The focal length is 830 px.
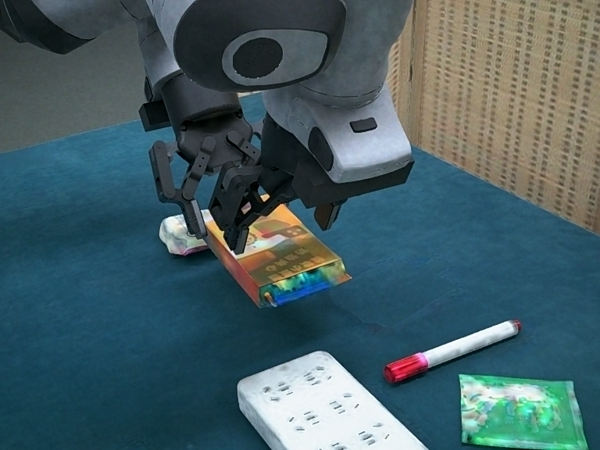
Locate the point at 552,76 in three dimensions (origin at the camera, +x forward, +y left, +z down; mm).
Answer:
(1336, -407, -239)

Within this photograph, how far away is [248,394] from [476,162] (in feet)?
3.186

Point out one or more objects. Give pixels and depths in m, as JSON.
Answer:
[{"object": "green sachet", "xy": [507, 406], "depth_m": 0.694}]

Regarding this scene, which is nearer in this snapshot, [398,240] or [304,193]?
[304,193]

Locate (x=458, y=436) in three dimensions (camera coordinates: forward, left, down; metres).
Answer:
(0.674, -0.128, 0.171)

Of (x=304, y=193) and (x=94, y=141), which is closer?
(x=304, y=193)

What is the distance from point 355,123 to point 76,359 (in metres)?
0.365

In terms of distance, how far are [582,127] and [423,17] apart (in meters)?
0.403

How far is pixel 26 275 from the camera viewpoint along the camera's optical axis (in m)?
0.913

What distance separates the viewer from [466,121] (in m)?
1.537

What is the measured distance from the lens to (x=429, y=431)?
679 millimetres

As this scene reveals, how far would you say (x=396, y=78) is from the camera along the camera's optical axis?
1.662m

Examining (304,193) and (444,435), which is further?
(444,435)

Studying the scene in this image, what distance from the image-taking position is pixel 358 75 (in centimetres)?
58.4

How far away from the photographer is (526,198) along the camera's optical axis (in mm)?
1460

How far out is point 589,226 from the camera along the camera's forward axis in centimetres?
135.6

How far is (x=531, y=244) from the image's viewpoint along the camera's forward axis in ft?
3.104

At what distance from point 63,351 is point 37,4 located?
32.3 centimetres
